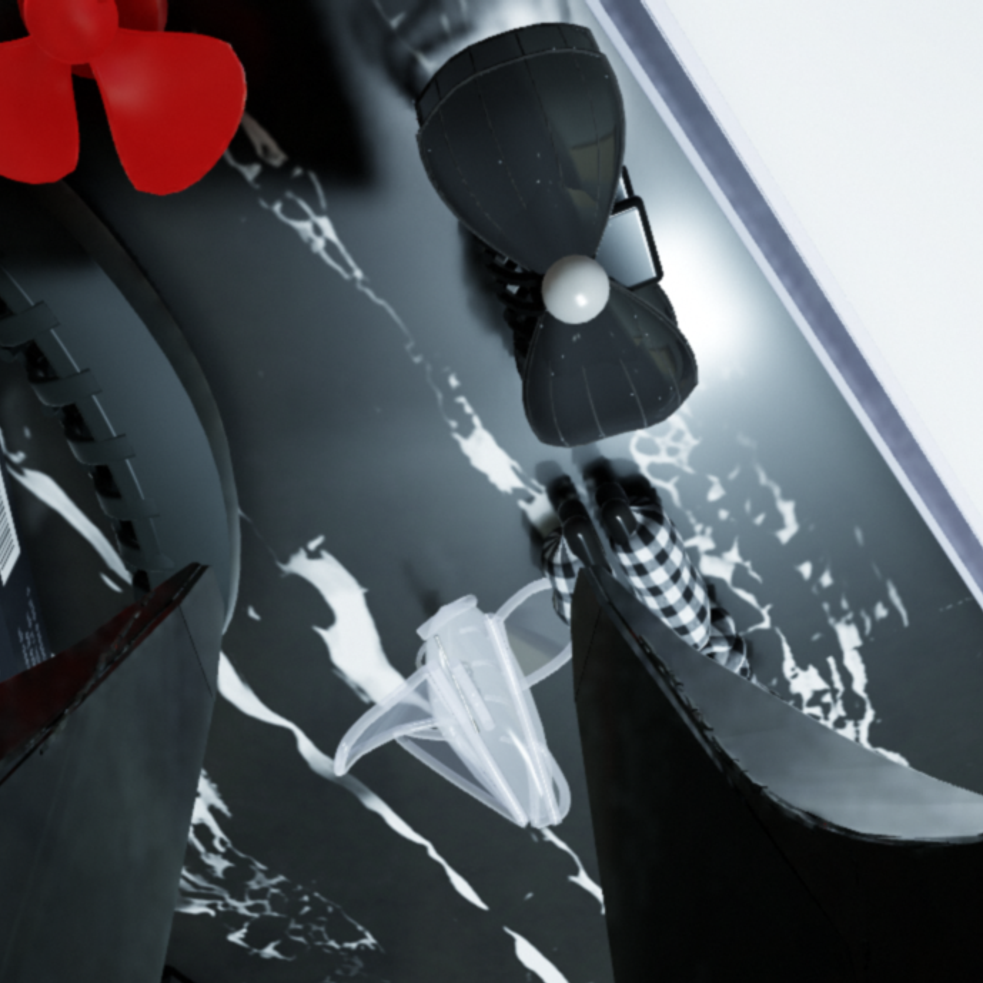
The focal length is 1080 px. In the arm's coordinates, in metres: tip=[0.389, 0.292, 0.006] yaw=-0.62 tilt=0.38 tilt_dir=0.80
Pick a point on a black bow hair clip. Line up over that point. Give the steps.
Black bow hair clip: pixel (569, 234)
Spot straight below the gripper: (385, 308)
Error right in the image ~ 0.029 m
Error up in the image ~ 0.026 m
Image right, in the arm's axes = (cos(yaw), sin(yaw)) = (cos(-0.62), sin(-0.62)) = (0.814, -0.581)
Image up, in the arm's axes = (-sin(yaw), cos(yaw)) = (0.581, 0.814)
Move = error right * image right + error up * image up = 0.029 * (0.814, -0.581) + 0.026 * (0.581, 0.814) = (0.039, 0.004) m
Goal = tip + move = (0.389, 0.292) + (0.039, 0.004) = (0.428, 0.296) m
Distance to move = sqrt(0.039**2 + 0.004**2) = 0.039 m
Lined up to begin with (within 0.02 m)? 0.039 >= 0.02, so no
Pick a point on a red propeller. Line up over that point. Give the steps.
Red propeller: pixel (189, 129)
Spot straight below the gripper: (385, 308)
Error right in the image ~ -0.031 m
Error up in the image ~ 0.039 m
Image right, in the arm's axes = (cos(yaw), sin(yaw)) = (cos(-0.62), sin(-0.62)) = (0.814, -0.581)
Image up, in the arm's axes = (-sin(yaw), cos(yaw)) = (0.581, 0.814)
Move = error right * image right + error up * image up = -0.031 * (0.814, -0.581) + 0.039 * (0.581, 0.814) = (-0.003, 0.050) m
Goal = tip + move = (0.389, 0.292) + (-0.003, 0.050) = (0.386, 0.342) m
Distance to move = sqrt((-0.003)**2 + 0.050**2) = 0.050 m
Lined up to begin with (within 0.02 m)? 0.050 >= 0.02, so no
